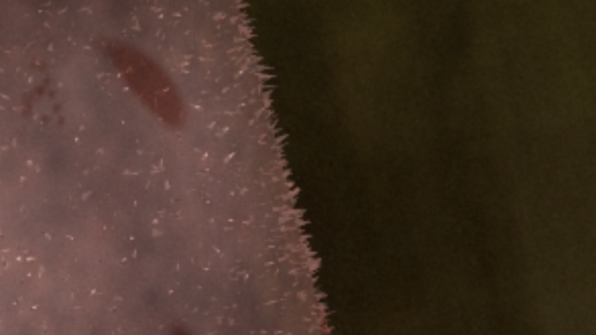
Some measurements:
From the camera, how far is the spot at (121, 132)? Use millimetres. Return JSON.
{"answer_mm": 148}
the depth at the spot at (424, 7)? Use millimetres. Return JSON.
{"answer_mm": 278}
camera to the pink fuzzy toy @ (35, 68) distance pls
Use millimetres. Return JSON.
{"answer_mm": 146}
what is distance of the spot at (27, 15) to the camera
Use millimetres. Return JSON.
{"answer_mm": 146}
